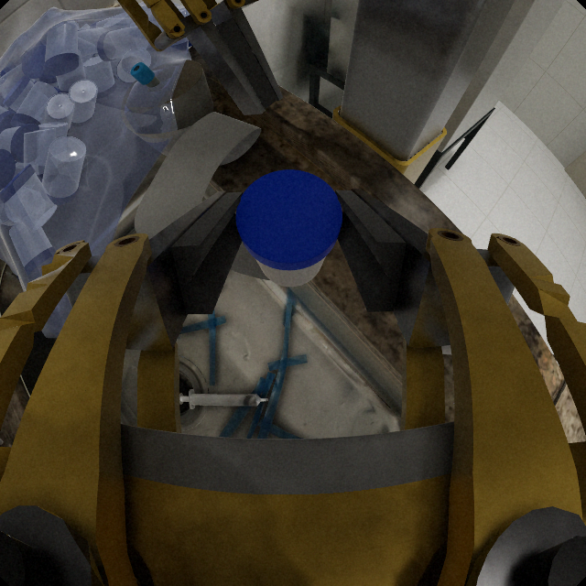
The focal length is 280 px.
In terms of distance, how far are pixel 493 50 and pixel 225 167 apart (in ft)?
2.133

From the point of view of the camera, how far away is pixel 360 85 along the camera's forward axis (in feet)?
1.034

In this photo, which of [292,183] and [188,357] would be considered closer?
[292,183]

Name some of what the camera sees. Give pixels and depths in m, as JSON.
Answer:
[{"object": "curled strip", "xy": [229, 138], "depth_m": 0.205}, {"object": "syringe", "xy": [198, 400], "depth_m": 0.332}, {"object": "blue strip", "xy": [265, 426], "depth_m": 0.334}]

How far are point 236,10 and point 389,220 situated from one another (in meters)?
0.162

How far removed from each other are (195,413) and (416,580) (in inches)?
15.68

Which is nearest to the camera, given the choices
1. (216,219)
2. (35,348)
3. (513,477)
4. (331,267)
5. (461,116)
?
(513,477)

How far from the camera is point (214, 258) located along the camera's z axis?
87mm

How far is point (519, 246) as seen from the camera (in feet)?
0.163

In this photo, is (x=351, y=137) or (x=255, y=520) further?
(x=351, y=137)

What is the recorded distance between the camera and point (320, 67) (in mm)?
792

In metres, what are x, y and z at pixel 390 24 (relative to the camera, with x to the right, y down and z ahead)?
(0.109, -0.301, 0.198)

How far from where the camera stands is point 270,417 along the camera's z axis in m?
0.336

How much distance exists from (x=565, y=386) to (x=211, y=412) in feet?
1.363

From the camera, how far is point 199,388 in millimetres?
358

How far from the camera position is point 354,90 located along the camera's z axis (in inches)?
12.99

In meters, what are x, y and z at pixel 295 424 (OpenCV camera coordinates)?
(0.003, 0.173, 0.342)

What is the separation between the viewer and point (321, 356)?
0.356 meters
